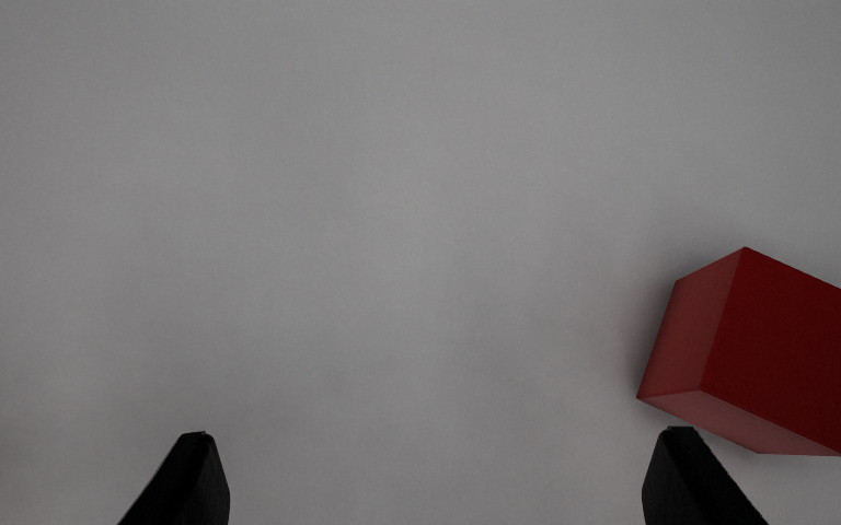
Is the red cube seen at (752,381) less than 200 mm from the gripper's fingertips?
yes

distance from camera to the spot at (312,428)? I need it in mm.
227 mm

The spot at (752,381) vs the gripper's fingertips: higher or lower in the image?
higher

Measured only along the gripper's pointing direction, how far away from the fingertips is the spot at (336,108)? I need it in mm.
159 mm

